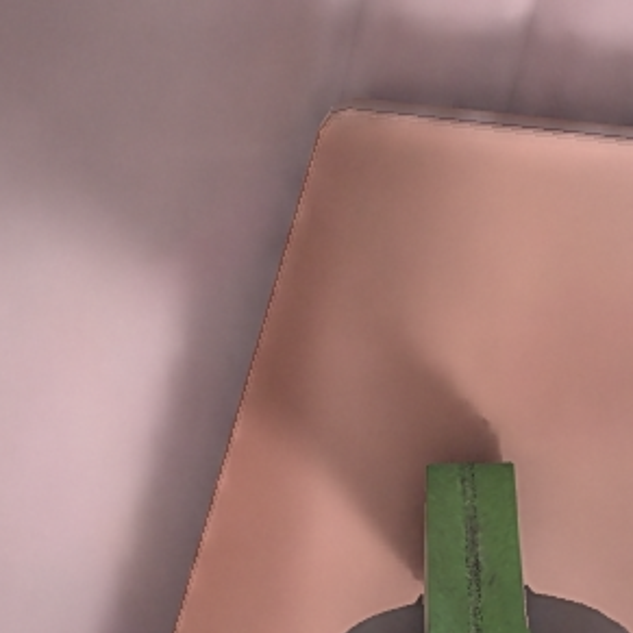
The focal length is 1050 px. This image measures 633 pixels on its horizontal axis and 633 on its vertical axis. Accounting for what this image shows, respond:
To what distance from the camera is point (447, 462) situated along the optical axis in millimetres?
153

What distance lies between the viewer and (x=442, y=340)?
147mm

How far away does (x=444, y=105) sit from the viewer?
0.15m

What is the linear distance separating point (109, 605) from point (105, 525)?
0.02 metres

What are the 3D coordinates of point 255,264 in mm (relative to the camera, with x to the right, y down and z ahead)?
(-9, -8, 158)

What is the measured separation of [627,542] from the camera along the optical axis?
154mm

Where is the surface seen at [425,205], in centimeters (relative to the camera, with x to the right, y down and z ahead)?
(1.5, -1.5, 14.0)

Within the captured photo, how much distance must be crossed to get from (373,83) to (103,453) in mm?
73

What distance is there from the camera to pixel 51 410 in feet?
0.56

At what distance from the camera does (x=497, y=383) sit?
0.485 feet

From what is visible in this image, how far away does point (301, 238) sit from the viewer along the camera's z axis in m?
0.14

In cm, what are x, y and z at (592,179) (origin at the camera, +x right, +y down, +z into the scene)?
(3.7, -1.8, 13.7)

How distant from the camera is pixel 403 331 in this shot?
147 mm

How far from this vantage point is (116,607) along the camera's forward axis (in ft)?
0.59
